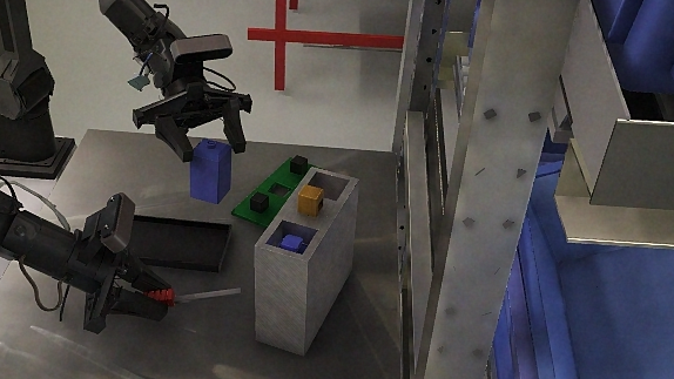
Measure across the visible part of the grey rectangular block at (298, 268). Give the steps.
Real size ≈ 22.9 cm
Edges: (273, 345), (331, 172)
Apparent size = √((331 − 273)² + (345 − 172)²) = 182 px
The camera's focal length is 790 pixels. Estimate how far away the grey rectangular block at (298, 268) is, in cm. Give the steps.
Distance = focal length × real size / apparent size = 790 × 22.9 / 182 = 99.4 cm
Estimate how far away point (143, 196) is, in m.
1.207
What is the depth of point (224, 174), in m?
1.039
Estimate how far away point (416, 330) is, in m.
0.992
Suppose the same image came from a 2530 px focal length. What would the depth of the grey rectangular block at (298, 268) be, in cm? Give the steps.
Distance = focal length × real size / apparent size = 2530 × 22.9 / 182 = 318.3 cm
